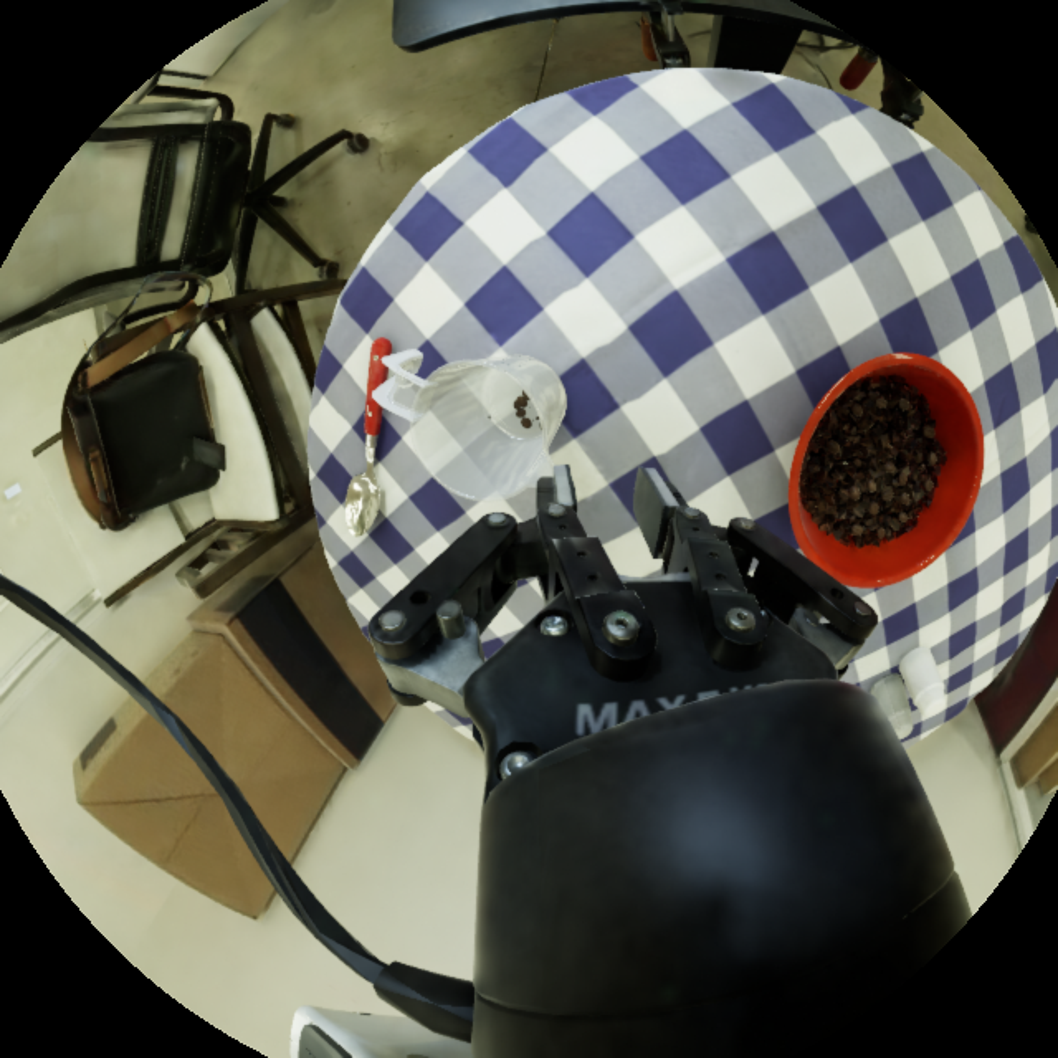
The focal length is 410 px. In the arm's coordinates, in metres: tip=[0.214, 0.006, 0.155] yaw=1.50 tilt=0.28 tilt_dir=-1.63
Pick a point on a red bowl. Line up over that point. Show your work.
Red bowl: pixel (966, 428)
Where the gripper would land: (624, 411)
Error right in the picture: about 0.242 m
Error up in the picture: about 0.054 m (measured in the arm's xy plane; from this camera angle, the point appears below the landing spot)
Picture right, in the arm's axes = (cos(yaw), sin(yaw)) = (cos(1.50), sin(1.50)) = (0.071, 0.997)
Picture up, in the arm's axes = (-sin(yaw), cos(yaw)) = (-0.997, 0.071)
Move = error right * picture right + error up * picture up = 0.242 * (0.071, 0.997) + 0.054 * (-0.997, 0.071) = (-0.037, 0.245) m
Target = tip + move = (0.214, 0.006) + (-0.037, 0.245) = (0.177, 0.251) m
Length of the move = sqrt((-0.037)^2 + 0.245^2) = 0.248 m
Already lined up (within 0.02 m)? 0.248 >= 0.02, so no
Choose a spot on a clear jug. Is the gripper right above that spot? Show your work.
Clear jug: pixel (453, 435)
Where the gripper would land: (624, 411)
Error right in the picture: about -0.107 m
Error up in the picture: about -0.014 m
Picture right, in the arm's axes = (cos(yaw), sin(yaw)) = (cos(1.50), sin(1.50)) = (0.071, 0.997)
Picture up, in the arm's axes = (-sin(yaw), cos(yaw)) = (-0.997, 0.071)
Move = error right * picture right + error up * picture up = -0.107 * (0.071, 0.997) + (-0.014) * (-0.997, 0.071) = (0.006, -0.108) m
Target = tip + move = (0.214, 0.006) + (0.006, -0.108) = (0.220, -0.102) m
Length of the move = sqrt(0.006^2 + (-0.108)^2) = 0.108 m
Lined up (within 0.02 m)? 0.108 >= 0.02, so no
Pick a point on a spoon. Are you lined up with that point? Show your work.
Spoon: pixel (361, 501)
Where the gripper would land: (624, 411)
Error right in the picture: about -0.239 m
Error up in the picture: about -0.105 m
Picture right, in the arm's axes = (cos(yaw), sin(yaw)) = (cos(1.50), sin(1.50)) = (0.071, 0.997)
Picture up, in the arm's axes = (-sin(yaw), cos(yaw)) = (-0.997, 0.071)
Move = error right * picture right + error up * picture up = -0.239 * (0.071, 0.997) + (-0.105) * (-0.997, 0.071) = (0.088, -0.246) m
Target = tip + move = (0.214, 0.006) + (0.088, -0.246) = (0.302, -0.240) m
Length of the move = sqrt(0.088^2 + (-0.246)^2) = 0.261 m
Lined up (within 0.02 m)? 0.261 >= 0.02, so no
